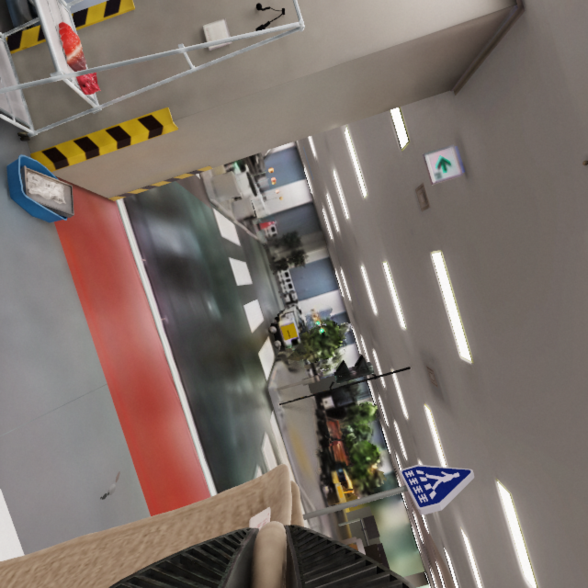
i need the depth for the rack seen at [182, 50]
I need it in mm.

About 1571 mm from the camera.

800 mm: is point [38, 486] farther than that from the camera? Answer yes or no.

Yes

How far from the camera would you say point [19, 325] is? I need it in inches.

Depth: 59.2 in.

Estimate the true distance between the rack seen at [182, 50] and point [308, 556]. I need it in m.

About 1.943 m apart.

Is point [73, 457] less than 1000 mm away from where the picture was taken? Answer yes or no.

No

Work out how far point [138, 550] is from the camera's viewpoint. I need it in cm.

18.4 cm, roughly.

